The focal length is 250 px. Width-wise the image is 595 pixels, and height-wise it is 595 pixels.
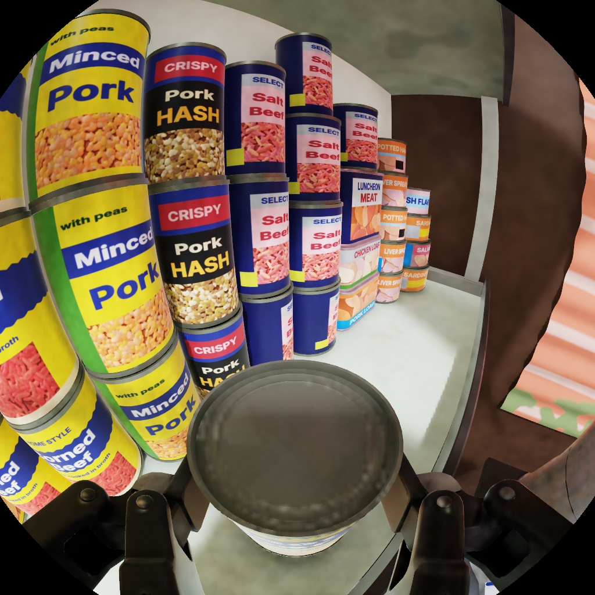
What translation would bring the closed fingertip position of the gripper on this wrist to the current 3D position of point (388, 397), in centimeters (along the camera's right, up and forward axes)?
(8.2, -2.8, 10.9)

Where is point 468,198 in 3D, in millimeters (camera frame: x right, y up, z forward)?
(302, 175, 339)

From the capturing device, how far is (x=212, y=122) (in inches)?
4.14

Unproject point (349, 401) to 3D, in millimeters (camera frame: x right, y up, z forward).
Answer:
(18, -36, 80)

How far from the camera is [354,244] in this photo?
0.25 meters

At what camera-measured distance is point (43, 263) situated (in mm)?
69

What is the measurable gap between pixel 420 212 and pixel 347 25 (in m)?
0.28

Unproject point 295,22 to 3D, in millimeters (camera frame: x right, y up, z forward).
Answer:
(-2, 286, 141)

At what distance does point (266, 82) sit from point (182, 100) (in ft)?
0.20

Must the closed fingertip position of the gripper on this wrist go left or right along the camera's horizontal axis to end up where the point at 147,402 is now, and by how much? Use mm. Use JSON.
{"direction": "left", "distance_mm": 82}

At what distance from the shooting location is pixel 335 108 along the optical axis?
0.20m

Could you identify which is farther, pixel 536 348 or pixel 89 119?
pixel 536 348

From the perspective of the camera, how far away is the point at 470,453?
0.48 m

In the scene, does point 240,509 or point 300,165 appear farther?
point 300,165

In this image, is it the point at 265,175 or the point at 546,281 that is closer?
the point at 265,175

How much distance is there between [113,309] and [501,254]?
1.683 ft

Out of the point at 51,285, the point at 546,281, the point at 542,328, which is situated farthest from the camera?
the point at 542,328

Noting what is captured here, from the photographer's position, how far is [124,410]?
106 millimetres

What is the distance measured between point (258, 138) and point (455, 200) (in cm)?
38.9

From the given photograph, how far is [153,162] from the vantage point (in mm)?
102

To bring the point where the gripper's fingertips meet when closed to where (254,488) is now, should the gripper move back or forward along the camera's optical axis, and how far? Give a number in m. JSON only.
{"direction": "back", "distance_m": 0.039}

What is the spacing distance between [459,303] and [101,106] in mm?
462

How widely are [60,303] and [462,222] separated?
0.52 metres

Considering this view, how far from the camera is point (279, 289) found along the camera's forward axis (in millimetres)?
188

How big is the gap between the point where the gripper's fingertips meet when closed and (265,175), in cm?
15.3

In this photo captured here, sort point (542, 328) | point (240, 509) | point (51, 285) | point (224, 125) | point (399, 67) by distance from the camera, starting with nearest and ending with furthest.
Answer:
point (240, 509), point (51, 285), point (224, 125), point (399, 67), point (542, 328)

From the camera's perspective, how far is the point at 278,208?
6.33 inches
